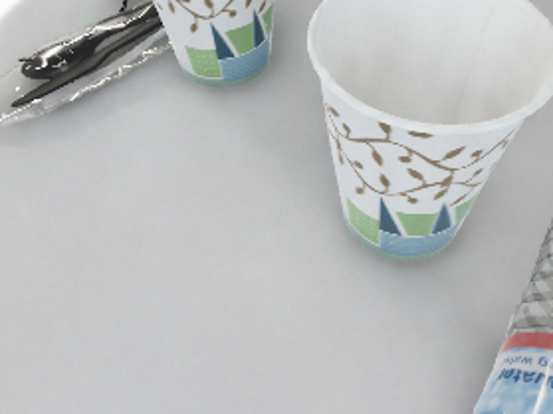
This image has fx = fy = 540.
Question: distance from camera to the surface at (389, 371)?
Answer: Somewhere near 23.6 cm.

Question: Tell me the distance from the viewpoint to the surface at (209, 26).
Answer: The depth is 28.3 cm.

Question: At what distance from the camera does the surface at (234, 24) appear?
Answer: That's 28.5 cm.

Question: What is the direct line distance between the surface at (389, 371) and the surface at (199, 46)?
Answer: approx 19.4 cm

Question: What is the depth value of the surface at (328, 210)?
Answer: Approximately 27.9 cm.

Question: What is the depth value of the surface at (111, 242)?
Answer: That's 27.7 cm.

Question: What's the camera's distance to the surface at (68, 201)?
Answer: Close to 29.2 cm.

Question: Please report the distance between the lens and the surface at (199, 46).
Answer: It's about 29.8 cm away.

